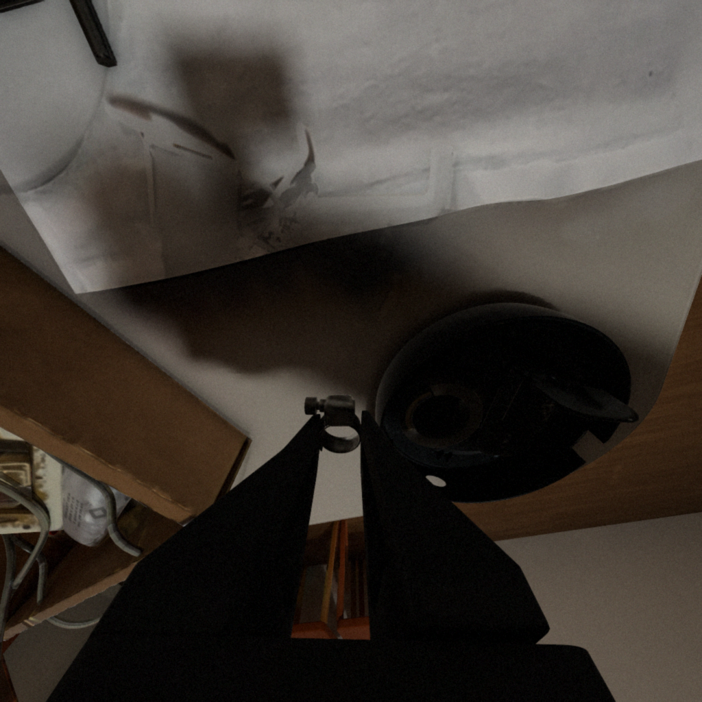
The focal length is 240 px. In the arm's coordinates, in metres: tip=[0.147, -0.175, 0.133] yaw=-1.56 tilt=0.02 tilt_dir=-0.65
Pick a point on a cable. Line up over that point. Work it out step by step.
Cable: at (22, 543)
Where the gripper would land: (343, 364)
Offset right in the picture ≈ -0.264 m
Offset up in the picture ≈ -0.160 m
Picture right, in the arm's axes = (cos(yaw), sin(yaw)) = (cos(-1.56), sin(-1.56)) = (0.011, -1.000)
Picture up, in the arm's axes = (-sin(yaw), cos(yaw)) = (1.000, 0.011)
Move = offset right × picture right + offset up × picture up = -0.264 × (0.011, -1.000) + (-0.160) × (1.000, 0.011) = (-0.163, 0.262) m
New position = tip + move = (0.147, -0.175) + (-0.163, 0.262) = (-0.016, 0.087) m
Distance to move = √((-0.163)² + 0.262²) = 0.309 m
Lined up to begin with (within 0.02 m)? 0.309 ≥ 0.02, so no
